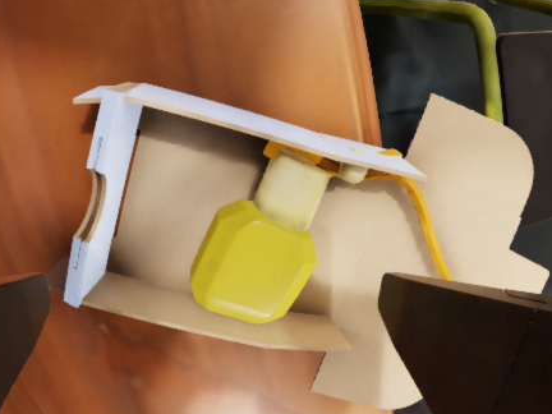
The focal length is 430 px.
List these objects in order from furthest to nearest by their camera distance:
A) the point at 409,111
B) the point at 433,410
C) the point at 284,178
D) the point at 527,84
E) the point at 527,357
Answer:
1. the point at 409,111
2. the point at 527,84
3. the point at 284,178
4. the point at 433,410
5. the point at 527,357

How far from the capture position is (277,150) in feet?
0.445

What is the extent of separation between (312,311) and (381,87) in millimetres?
560

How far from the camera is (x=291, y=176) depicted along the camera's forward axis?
13.2 centimetres

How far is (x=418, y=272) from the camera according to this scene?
166mm

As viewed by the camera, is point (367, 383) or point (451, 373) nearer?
point (451, 373)

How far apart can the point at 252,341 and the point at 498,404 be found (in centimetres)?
8.9

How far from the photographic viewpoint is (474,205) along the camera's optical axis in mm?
159

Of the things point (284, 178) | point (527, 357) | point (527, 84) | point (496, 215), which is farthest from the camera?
point (527, 84)

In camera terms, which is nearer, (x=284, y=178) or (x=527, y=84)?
(x=284, y=178)

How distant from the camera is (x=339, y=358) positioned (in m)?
0.173

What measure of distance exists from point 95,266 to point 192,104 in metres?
0.061

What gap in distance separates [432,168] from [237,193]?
0.073 meters

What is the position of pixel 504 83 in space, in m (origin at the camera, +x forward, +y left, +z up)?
(0.392, -0.235, 0.124)

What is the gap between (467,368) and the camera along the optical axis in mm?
73

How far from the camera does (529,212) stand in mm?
437

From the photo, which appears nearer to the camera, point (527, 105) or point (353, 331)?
point (353, 331)

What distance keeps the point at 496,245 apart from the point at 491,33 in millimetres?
317

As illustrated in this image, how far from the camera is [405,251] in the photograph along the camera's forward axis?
0.164m

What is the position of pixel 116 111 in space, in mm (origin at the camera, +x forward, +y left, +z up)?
(108, 42, 26)

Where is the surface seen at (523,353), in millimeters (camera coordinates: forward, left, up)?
(60, -40, -23)

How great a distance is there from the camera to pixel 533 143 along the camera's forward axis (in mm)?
414

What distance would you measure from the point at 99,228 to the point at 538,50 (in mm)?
459
